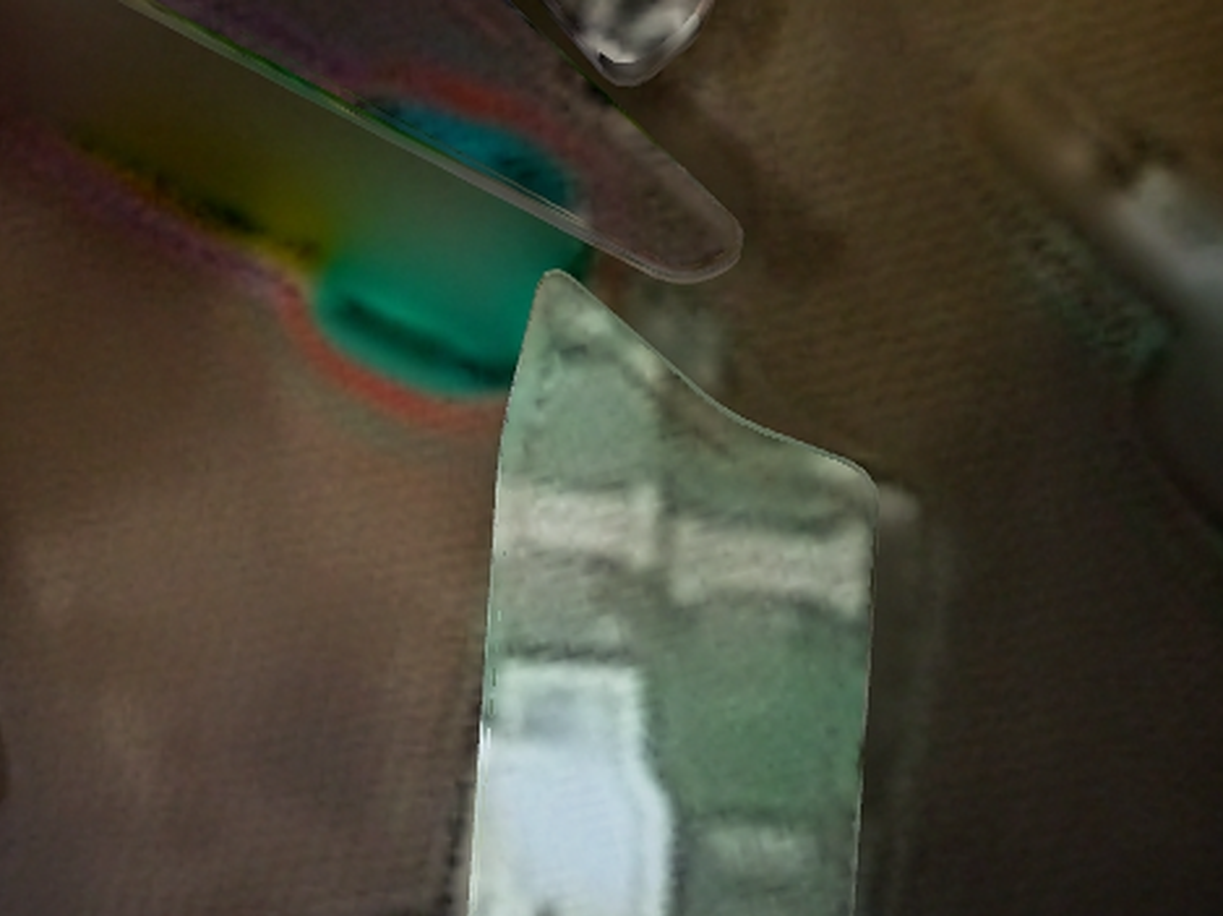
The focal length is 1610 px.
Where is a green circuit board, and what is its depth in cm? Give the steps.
Location: (681, 695)
Opposite edges: (485, 654), (867, 680)
Size in pixels = √((867 − 485)² + (680 − 654)²) = 383 px
Actual size ≈ 3.3 cm
Depth = focal length × actual size / size in pixels = 1610 × 3.3 / 383 = 13.9 cm
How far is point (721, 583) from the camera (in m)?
0.140
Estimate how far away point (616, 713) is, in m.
0.141
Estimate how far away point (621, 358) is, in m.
0.141
